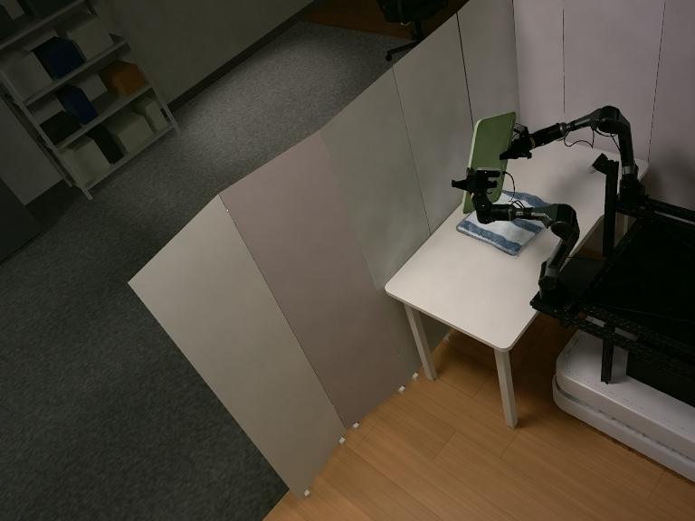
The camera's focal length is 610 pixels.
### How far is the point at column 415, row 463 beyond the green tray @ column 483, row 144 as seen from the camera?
0.59 meters

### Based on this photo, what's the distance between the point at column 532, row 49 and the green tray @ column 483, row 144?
0.79 meters

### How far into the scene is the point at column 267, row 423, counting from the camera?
2.46 meters

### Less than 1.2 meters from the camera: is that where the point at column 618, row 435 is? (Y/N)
N

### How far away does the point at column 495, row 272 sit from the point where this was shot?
2.51 meters

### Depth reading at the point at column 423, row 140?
2.48 meters

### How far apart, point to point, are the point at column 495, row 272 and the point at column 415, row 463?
1.00 meters

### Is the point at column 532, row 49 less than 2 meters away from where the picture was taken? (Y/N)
N

